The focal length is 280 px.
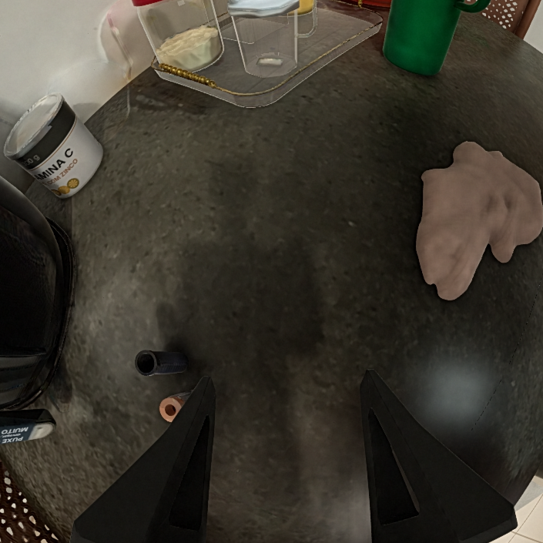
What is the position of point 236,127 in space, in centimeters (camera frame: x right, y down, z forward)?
(-4.0, -16.4, 29.4)

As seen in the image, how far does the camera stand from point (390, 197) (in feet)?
0.822

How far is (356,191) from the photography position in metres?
0.255

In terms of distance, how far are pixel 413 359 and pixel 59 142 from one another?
0.413 m

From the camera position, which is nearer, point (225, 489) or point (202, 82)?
point (225, 489)

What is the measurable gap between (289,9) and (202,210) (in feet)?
0.816

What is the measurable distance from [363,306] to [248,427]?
136 mm

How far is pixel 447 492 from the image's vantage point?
4.3 centimetres

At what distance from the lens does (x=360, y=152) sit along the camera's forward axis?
0.268 m

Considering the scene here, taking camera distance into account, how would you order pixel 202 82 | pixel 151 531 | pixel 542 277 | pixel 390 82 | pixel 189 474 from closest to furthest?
pixel 151 531 → pixel 189 474 → pixel 542 277 → pixel 202 82 → pixel 390 82

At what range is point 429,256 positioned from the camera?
0.217 metres

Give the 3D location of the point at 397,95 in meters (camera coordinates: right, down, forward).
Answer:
(0.161, -0.229, 0.293)

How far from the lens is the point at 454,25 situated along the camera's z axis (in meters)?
0.213

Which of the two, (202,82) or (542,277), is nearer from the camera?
(542,277)

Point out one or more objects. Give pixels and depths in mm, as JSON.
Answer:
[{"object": "clear jar", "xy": [195, 38], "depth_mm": 278}, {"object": "small dark tube", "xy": [158, 363], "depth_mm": 172}, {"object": "small clear container", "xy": [268, 55], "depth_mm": 274}, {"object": "pinkish-brown cloth", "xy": [484, 189], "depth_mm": 218}, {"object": "green flask", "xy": [413, 36], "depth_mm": 249}, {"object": "white supplement can", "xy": [76, 164], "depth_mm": 268}]

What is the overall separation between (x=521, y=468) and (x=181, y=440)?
32.8cm

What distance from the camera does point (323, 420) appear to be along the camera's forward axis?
0.659 ft

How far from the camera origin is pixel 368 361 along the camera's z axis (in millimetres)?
211
